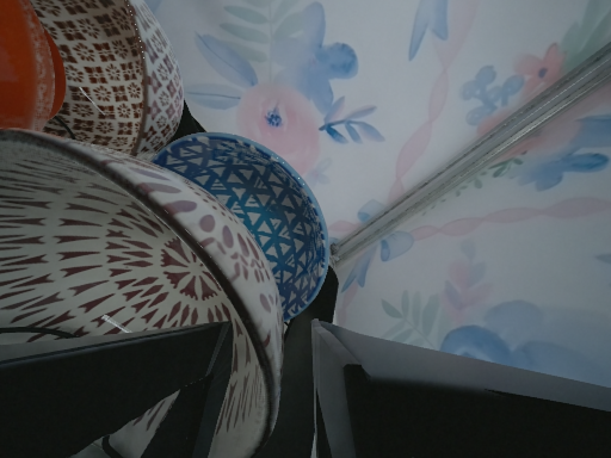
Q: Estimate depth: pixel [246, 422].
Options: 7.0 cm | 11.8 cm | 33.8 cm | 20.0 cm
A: 7.0 cm
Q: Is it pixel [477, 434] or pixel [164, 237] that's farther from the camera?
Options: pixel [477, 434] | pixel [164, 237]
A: pixel [164, 237]
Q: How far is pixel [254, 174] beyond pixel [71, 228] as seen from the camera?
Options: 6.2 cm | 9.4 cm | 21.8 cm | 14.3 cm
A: 6.2 cm
